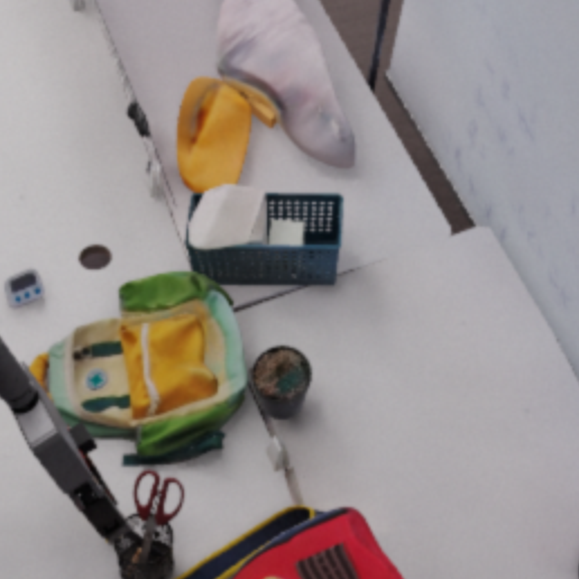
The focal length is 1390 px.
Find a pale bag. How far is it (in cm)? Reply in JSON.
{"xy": [254, 28], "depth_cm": 286.7}
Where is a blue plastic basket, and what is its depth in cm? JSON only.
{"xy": [322, 261], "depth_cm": 251.7}
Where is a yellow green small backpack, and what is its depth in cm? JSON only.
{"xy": [176, 337], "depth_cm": 242.8}
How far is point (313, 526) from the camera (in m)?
2.121
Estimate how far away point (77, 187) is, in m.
2.704
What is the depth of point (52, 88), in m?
2.870
